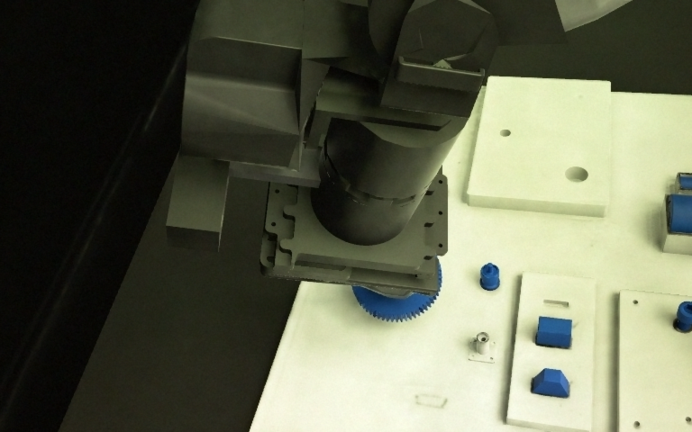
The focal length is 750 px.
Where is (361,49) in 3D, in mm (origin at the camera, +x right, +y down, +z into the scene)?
(6, -65, 295)

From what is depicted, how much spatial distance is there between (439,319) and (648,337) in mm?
136

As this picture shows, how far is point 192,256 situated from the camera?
607 millimetres

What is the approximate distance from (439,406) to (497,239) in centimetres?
14.6

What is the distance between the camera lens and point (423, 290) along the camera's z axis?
422 mm

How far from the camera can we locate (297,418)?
49.1cm

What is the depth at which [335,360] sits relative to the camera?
0.516 meters

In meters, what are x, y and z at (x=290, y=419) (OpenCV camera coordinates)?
(-0.036, 0.133, 0.490)

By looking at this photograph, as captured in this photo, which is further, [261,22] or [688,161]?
[688,161]

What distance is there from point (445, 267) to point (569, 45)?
30.2 centimetres

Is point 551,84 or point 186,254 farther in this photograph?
point 551,84

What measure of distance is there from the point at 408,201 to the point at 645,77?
42.0 cm

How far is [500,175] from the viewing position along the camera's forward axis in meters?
0.596

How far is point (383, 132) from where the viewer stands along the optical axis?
31.0 centimetres

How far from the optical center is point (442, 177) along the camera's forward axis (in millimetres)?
434

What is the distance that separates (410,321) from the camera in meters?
0.530

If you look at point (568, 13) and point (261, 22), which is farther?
point (261, 22)
